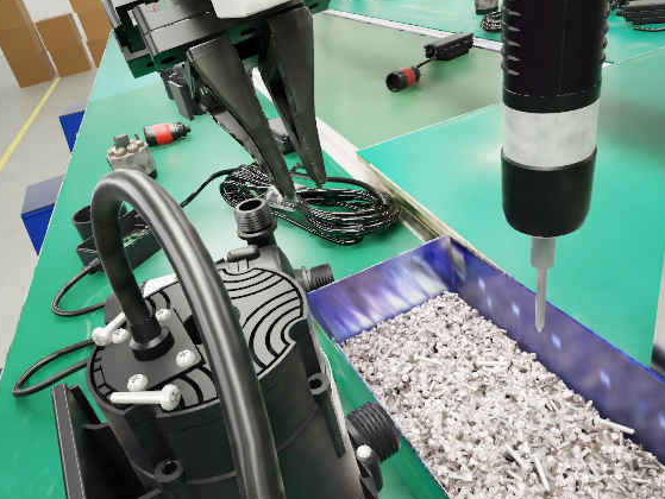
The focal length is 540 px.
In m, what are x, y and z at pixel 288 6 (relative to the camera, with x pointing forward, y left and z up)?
(0.224, 0.019, 0.102)

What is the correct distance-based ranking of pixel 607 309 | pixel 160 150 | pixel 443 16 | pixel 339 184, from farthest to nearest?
pixel 443 16 → pixel 160 150 → pixel 339 184 → pixel 607 309

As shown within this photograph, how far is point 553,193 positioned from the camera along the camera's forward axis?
202 mm

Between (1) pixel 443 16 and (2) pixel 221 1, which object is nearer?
(2) pixel 221 1

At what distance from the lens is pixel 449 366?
0.35 m

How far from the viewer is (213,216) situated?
0.65 m

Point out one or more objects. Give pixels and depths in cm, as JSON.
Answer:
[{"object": "pump cable", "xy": [264, 498], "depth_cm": 7.4}]

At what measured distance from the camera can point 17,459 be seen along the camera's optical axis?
37.8 cm

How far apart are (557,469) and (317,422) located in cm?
18.5

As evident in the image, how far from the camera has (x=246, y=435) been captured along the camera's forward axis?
74 millimetres

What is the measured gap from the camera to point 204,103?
0.862 ft

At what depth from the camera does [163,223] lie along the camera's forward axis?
85 millimetres

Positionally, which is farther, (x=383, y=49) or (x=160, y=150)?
(x=383, y=49)

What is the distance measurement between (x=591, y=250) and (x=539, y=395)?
131mm

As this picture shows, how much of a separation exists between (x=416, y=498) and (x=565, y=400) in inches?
4.13

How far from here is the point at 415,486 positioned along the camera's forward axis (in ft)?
0.91

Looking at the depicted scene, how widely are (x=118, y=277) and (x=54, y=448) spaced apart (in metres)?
0.31

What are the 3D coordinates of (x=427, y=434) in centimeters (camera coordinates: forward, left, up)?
(31.7, -5.6, -10.8)
